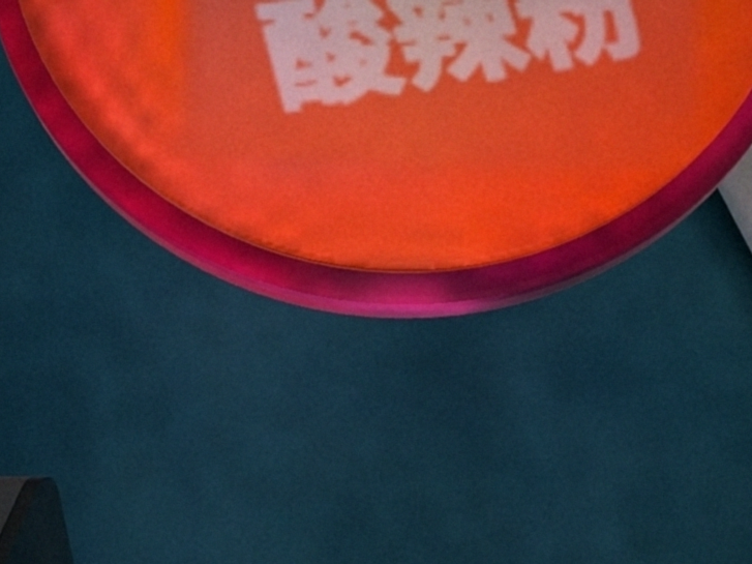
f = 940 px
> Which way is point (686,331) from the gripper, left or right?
Right
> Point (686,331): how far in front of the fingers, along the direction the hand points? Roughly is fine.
5 inches
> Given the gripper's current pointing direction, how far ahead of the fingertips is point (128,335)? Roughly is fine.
5 inches
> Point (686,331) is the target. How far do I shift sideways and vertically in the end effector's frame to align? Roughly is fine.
Right: 3 inches / down: 2 inches
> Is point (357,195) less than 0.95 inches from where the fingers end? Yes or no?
No
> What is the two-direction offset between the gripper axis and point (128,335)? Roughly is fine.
Left: 3 inches / down: 2 inches
